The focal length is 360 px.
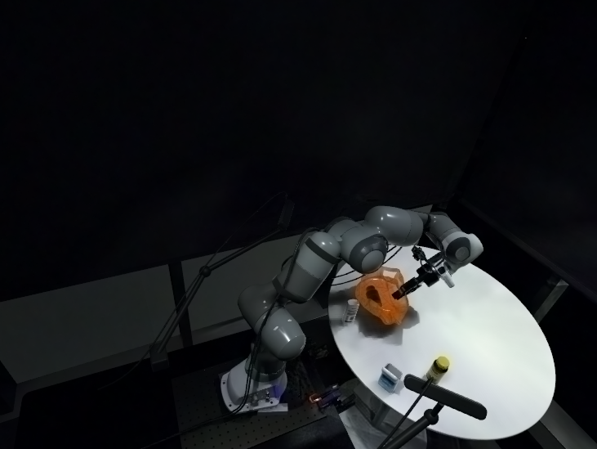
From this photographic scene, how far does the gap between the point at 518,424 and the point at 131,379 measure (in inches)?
51.47

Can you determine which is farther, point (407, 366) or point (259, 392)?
point (407, 366)

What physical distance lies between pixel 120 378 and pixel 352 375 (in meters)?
1.572

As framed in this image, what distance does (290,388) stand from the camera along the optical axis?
127.2 cm

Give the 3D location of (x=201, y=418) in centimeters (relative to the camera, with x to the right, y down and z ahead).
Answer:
(-31.0, 62.6, 116.8)

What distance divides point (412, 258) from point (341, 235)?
870 millimetres

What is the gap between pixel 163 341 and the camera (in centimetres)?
130.4

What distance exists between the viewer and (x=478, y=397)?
1.245 metres

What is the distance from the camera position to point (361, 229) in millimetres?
1011

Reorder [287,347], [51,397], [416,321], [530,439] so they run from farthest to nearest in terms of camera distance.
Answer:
[530,439] > [416,321] > [51,397] > [287,347]

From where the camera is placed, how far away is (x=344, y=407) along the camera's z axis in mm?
1322

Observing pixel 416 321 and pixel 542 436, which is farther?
pixel 542 436

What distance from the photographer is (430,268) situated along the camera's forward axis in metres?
1.252

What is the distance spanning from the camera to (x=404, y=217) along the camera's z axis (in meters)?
1.033

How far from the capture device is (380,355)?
4.365ft

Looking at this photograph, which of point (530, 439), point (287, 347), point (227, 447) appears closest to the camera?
point (287, 347)

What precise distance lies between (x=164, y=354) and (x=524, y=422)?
1242 millimetres

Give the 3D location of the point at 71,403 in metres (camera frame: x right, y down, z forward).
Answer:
(-0.732, 0.583, 1.180)

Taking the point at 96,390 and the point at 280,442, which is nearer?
the point at 280,442

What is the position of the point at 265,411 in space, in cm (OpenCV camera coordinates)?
(-10.4, 61.1, 117.8)

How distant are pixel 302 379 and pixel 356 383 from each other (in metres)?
1.183

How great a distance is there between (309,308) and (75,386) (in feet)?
5.795

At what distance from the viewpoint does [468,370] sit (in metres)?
1.321
